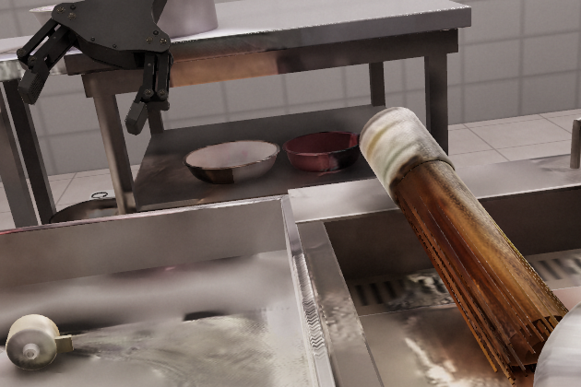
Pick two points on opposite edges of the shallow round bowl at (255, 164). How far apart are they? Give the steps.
Actual size ≈ 20.7 cm
Edge pixels: (188, 167), (276, 156)
Apparent size = sqrt((276 - 188)^2 + (167 - 156)^2) = 89 px
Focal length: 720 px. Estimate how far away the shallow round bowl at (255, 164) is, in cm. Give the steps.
Depth = focal length * actual size / apparent size = 720 * 20.7 / 89 = 167.5 cm
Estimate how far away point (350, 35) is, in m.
1.416
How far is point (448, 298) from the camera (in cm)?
59.0
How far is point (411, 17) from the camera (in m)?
1.412
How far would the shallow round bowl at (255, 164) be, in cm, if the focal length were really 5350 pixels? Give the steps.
Depth = focal length * actual size / apparent size = 5350 * 20.7 / 89 = 1244.3 cm
